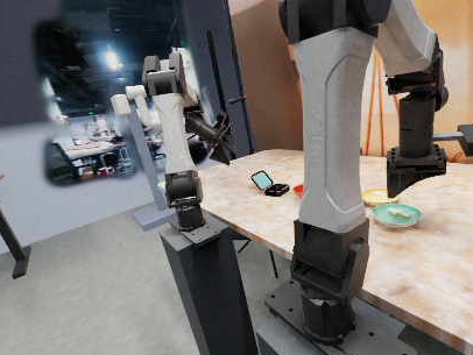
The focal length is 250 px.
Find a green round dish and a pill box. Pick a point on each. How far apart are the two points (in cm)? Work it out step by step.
Green round dish: at (383, 218), depth ≈ 57.5 cm
Pill box: at (261, 182), depth ≈ 85.1 cm
Offset across the image ≈ 30.5 cm
Depth offset = 85.1 − 57.5 = 27.6 cm
Distance = √(offset across the image² + depth offset²) = √(30.5² + 27.6²) = 41.1 cm
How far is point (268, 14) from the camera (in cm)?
116.5
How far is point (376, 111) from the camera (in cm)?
99.4
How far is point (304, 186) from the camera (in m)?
0.289
